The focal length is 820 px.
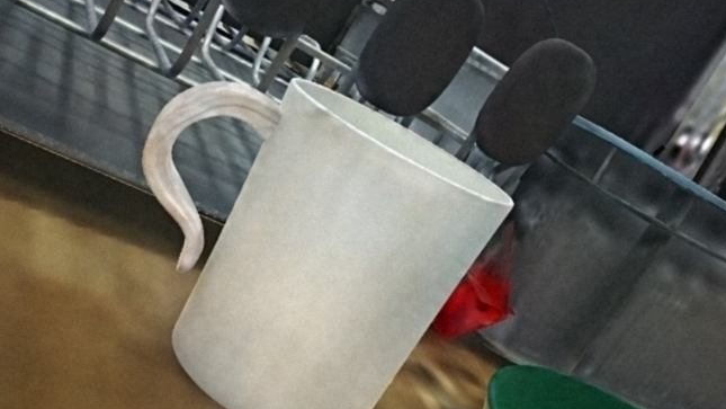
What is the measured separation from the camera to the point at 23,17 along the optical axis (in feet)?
1.260

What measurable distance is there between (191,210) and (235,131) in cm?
20.4

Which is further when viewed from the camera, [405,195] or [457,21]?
[457,21]

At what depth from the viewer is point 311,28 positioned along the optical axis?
64.1cm

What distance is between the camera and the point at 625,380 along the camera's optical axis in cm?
43.0

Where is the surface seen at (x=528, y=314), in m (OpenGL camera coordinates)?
(0.080, -0.053, -0.394)

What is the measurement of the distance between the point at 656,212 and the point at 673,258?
30mm

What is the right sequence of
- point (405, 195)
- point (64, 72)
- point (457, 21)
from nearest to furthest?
point (405, 195) → point (457, 21) → point (64, 72)

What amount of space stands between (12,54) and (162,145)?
0.490 feet

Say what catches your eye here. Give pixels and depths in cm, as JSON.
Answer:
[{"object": "white mug", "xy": [307, 307], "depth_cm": 20.9}]

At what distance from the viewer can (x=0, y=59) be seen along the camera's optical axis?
0.314 metres

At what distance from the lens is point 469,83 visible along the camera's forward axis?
0.473m

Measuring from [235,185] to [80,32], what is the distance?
8.6 centimetres

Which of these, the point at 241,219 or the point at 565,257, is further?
the point at 565,257

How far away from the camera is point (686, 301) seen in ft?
1.374

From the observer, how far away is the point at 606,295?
0.396 m

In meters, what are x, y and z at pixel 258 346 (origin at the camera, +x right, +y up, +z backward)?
(-0.027, -0.037, -0.214)

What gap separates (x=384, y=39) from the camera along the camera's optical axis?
12.26 inches
